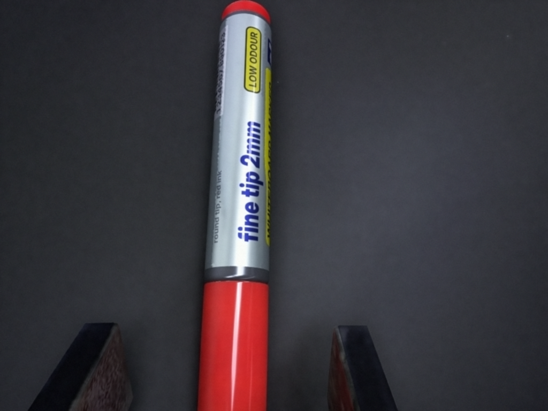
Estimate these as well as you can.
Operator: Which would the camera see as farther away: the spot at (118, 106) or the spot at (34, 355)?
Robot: Ranking the spot at (118, 106) and the spot at (34, 355) by depth, the farther comes out as the spot at (118, 106).
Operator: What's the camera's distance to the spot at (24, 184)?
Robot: Relative to the camera, the spot at (24, 184) sits at a depth of 5.0 inches.
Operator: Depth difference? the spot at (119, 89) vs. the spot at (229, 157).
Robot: Along the depth axis, the spot at (119, 89) lies beyond the spot at (229, 157) by 1.1 inches.
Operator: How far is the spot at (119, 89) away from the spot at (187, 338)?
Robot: The distance of the spot at (119, 89) from the spot at (187, 338) is about 3.5 inches.
